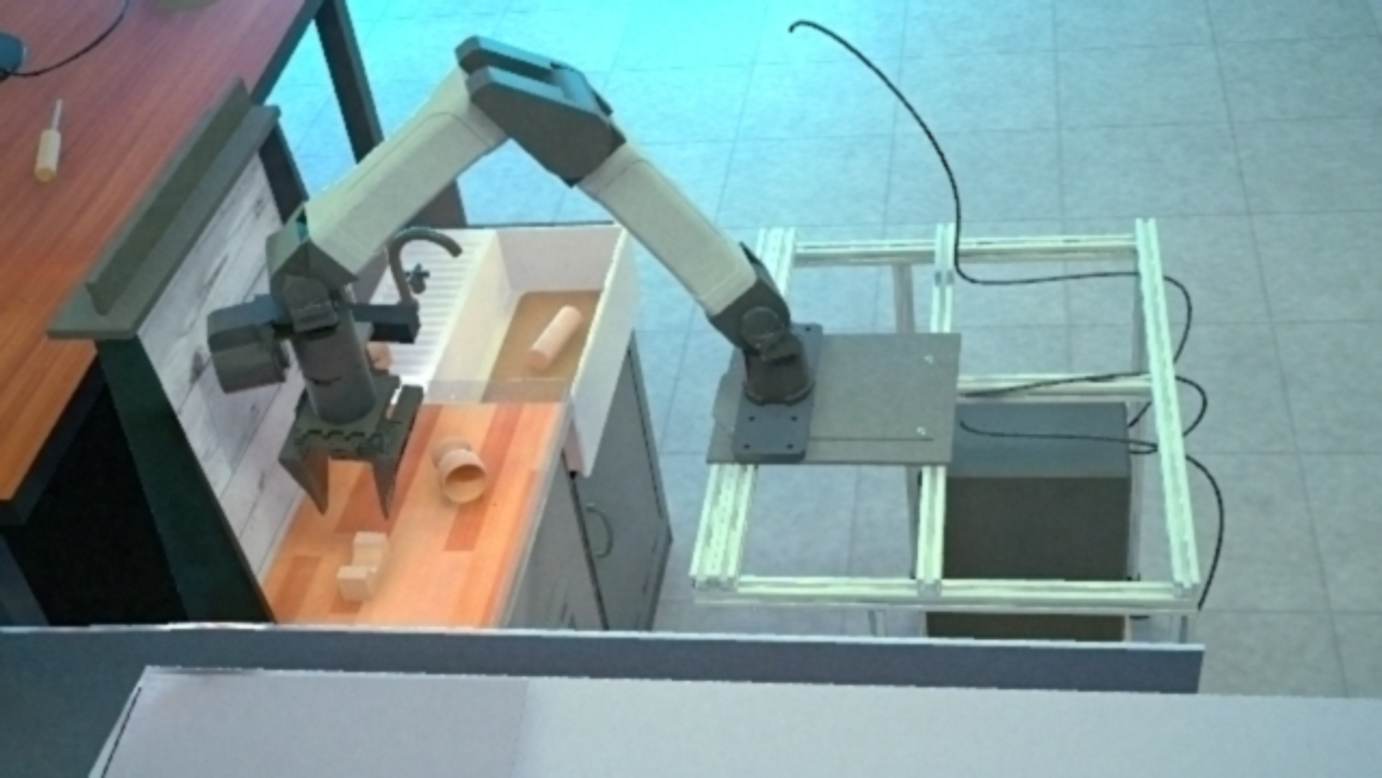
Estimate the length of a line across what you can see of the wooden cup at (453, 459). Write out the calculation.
Actual span ≈ 6.8 cm
Endpoints: (443, 438), (473, 498)
Apparent span = sqrt((473 - 443)^2 + (498 - 438)^2) = 67 px
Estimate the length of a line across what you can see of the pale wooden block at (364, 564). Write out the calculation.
Actual span ≈ 6.8 cm
Endpoints: (349, 600), (378, 534)
Apparent span = sqrt((378 - 349)^2 + (600 - 534)^2) = 72 px
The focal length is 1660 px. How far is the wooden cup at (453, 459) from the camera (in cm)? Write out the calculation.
Distance from the camera = focal length * actual span / apparent span = 1660 * 6.8 / 67 = 168.5 cm
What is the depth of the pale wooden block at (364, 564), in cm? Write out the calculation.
Distance from the camera = focal length * actual span / apparent span = 1660 * 6.8 / 72 = 156.8 cm
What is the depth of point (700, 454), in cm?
248.6
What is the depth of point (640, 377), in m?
2.137
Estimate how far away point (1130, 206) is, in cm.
285.2
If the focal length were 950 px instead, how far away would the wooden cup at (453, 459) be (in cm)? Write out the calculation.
Distance from the camera = focal length * actual span / apparent span = 950 * 6.8 / 67 = 96.4 cm
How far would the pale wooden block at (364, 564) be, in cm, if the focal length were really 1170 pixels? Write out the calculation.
Distance from the camera = focal length * actual span / apparent span = 1170 * 6.8 / 72 = 110.5 cm
